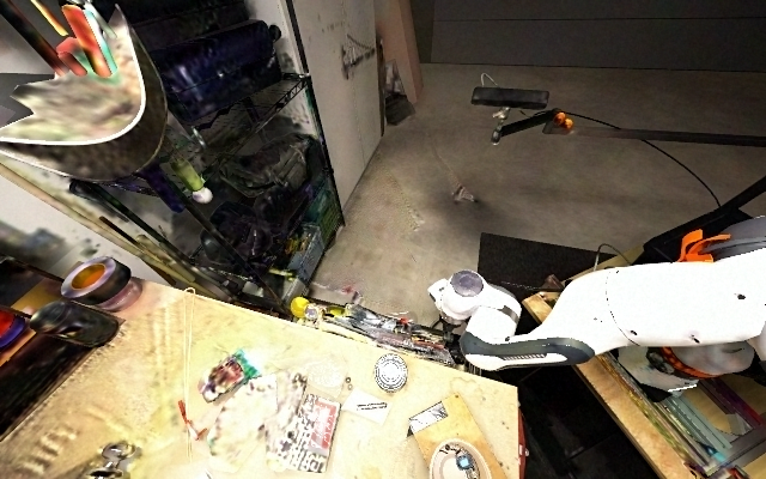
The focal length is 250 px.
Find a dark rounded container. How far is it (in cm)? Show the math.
Position in the image: (59, 321)
Opposite edges: (70, 341), (80, 305)
Size in pixels = sqrt((80 - 70)^2 + (341 - 305)^2) = 37 px
Physical size: about 9.7 cm
Depth = focal length * physical size / size in pixels = 250 * 9.7 / 37 = 65.5 cm
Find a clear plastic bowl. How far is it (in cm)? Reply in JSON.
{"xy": [437, 471], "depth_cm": 52.6}
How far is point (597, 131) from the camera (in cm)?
75.1
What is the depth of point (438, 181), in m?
2.421
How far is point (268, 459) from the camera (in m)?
0.550
